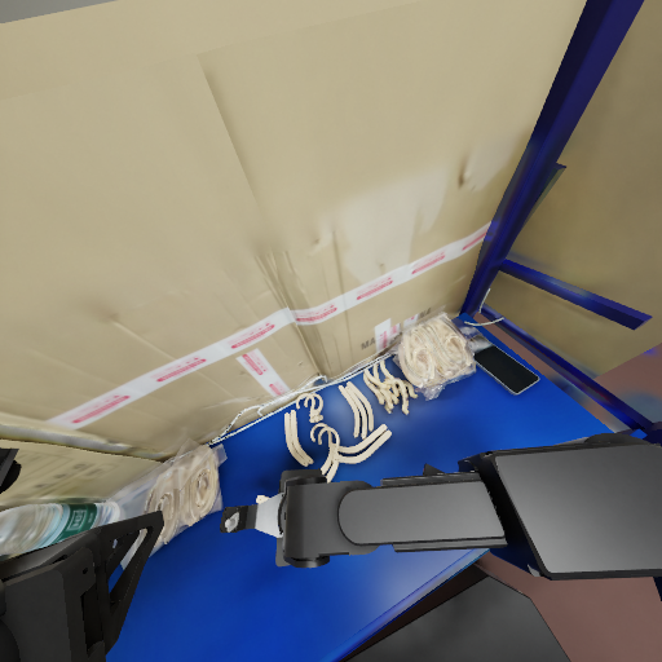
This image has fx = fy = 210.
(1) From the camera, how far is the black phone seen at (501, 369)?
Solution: 0.499m
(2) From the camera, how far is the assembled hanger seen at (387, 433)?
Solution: 0.455m
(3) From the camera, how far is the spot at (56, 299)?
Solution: 0.225m
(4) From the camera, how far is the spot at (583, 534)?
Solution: 0.161m
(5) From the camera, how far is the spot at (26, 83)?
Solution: 0.169m
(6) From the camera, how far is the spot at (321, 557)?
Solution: 0.210m
